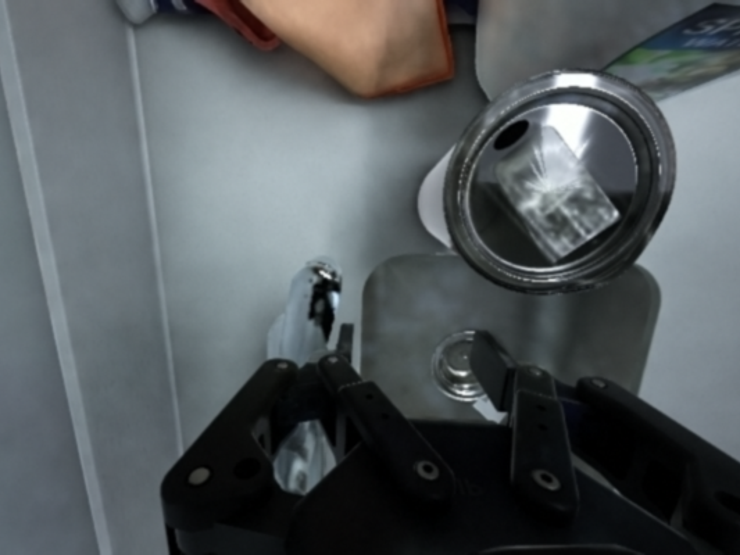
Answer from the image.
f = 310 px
The z-distance from the camera to pixel (x=457, y=2) is 23.4 cm.
The camera is separated from pixel (x=385, y=505) by 6.6 cm.
Checking pixel (x=90, y=258) against pixel (x=256, y=457), the farther from the camera turns out to be pixel (x=90, y=258).
Of the two, pixel (x=186, y=462) and pixel (x=500, y=429), the one nearest the camera is pixel (x=186, y=462).
The segment joining pixel (x=256, y=457) and pixel (x=575, y=330) has a length of 45.0 cm.
Pixel (x=575, y=330) is at a depth of 41.9 cm.
